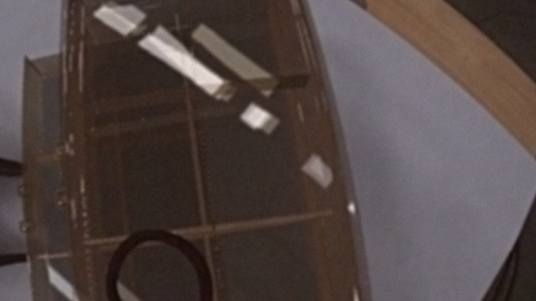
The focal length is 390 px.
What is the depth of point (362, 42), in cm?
29.0
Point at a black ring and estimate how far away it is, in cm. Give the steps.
Pixel: (206, 296)
Edges: (105, 287), (213, 287)
Size in pixels = 213 - 105 = 108 px
Actual size ≈ 4.4 cm
Depth = focal length * actual size / size in pixels = 390 * 4.4 / 108 = 15.9 cm
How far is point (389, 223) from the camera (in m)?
0.267
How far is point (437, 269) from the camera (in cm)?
26.1
